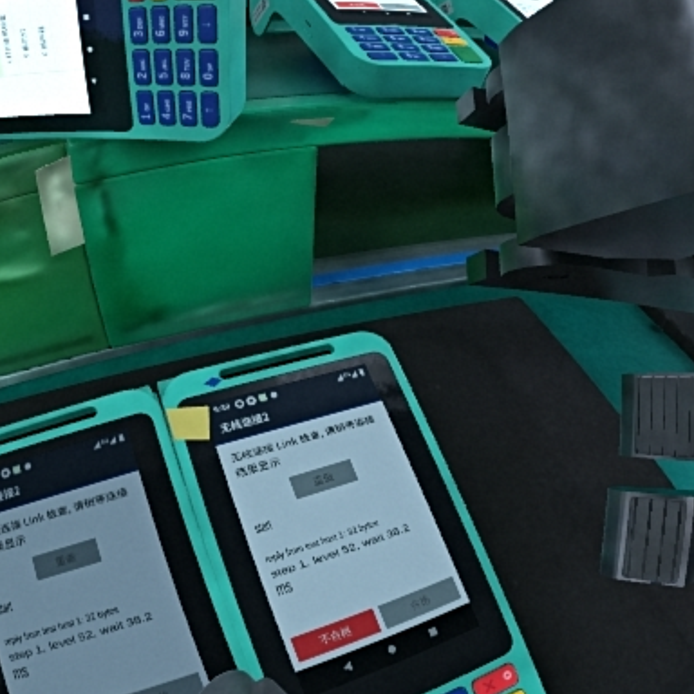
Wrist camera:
How far into the scene is the spot at pixel (x=232, y=313), counting from the camera? No need to be exact.

29 centimetres

Which of these two is further from the camera: the spot at pixel (x=235, y=123), the spot at pixel (x=56, y=15)?

The spot at pixel (x=235, y=123)

In terms of distance to the camera, which is greater: the spot at pixel (x=329, y=378) or the spot at pixel (x=468, y=80)?

The spot at pixel (x=468, y=80)

Depth estimate for the spot at pixel (x=284, y=194), please. No need to be exact.

26 centimetres

